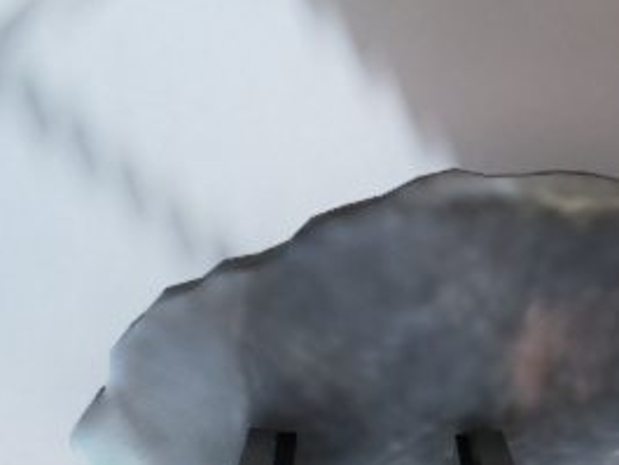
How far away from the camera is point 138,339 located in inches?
5.34

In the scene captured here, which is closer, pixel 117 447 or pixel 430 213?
pixel 430 213

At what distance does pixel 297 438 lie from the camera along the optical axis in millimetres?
141

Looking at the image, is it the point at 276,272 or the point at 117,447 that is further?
the point at 117,447

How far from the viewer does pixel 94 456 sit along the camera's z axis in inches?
6.13

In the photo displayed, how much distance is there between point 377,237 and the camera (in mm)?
120

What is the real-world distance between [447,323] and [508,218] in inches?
0.69

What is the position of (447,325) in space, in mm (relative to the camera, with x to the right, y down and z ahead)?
(19, 13, 127)

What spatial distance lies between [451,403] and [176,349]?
4.1 centimetres

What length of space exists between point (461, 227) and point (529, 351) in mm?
24

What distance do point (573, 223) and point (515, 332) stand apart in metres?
0.019

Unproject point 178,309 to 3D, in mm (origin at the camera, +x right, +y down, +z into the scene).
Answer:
(-18, 11, 132)

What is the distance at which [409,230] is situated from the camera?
0.120 m

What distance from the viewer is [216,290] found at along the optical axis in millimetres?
129

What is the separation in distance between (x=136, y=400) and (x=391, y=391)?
39 millimetres

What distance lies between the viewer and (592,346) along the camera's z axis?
0.426 feet

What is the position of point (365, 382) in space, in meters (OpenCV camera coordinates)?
(0.008, 0.022, 0.133)

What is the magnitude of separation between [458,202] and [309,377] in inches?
1.40

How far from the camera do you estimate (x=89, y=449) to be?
0.505ft

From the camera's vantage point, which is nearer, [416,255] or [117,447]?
[416,255]

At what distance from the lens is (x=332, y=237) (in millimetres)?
121
